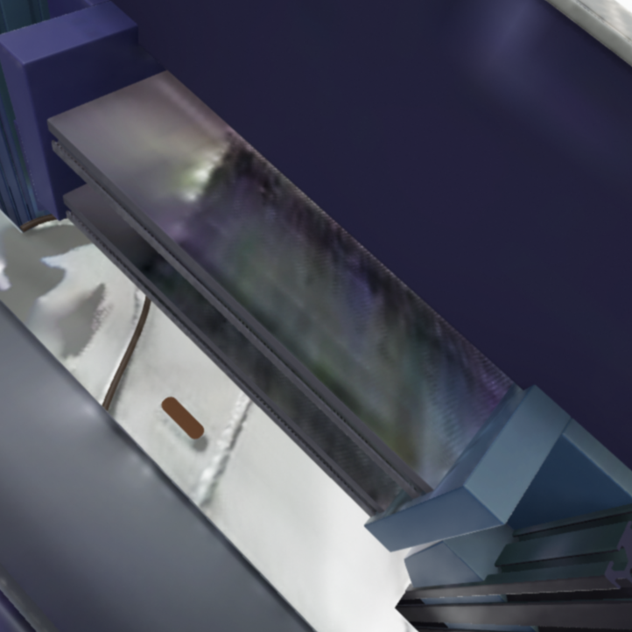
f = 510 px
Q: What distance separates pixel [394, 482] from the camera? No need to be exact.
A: 26 cm
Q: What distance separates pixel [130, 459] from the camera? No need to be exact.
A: 24 cm
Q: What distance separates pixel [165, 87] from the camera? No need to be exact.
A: 28 cm
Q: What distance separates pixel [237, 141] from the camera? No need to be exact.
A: 28 cm
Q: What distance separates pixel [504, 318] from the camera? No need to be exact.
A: 21 cm
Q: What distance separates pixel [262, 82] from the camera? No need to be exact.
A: 22 cm
